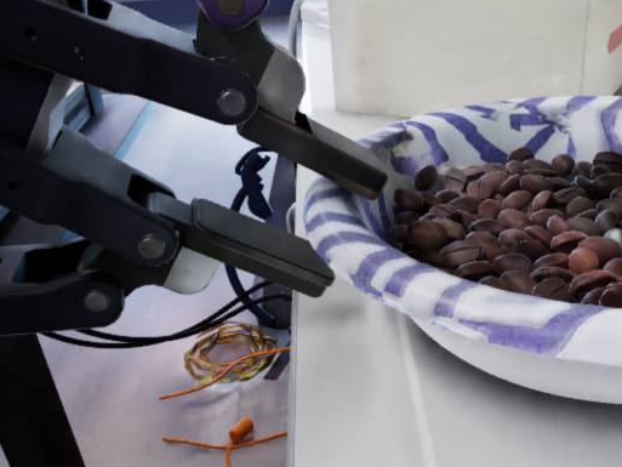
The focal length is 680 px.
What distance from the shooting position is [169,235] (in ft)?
0.52

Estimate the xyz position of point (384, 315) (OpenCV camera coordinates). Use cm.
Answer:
(2.1, 2.3, 18.5)

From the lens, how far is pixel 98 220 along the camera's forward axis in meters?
0.15

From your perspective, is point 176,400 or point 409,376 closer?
point 409,376

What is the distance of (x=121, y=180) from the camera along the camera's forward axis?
164mm

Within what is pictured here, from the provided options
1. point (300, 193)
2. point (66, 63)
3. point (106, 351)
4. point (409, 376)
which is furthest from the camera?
point (106, 351)

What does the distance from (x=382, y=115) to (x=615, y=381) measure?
255mm

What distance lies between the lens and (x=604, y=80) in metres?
0.34

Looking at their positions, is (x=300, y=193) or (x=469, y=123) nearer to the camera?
(x=469, y=123)

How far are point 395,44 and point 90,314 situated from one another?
0.23 m

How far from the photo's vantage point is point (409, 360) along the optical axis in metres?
0.17

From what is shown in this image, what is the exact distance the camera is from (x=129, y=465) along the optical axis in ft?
4.50

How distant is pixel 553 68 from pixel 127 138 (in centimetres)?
50.1

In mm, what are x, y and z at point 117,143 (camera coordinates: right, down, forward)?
(-187, -86, 681)

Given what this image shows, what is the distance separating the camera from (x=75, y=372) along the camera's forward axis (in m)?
1.69

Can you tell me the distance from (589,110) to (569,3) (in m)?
0.09

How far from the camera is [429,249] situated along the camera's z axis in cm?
18.1

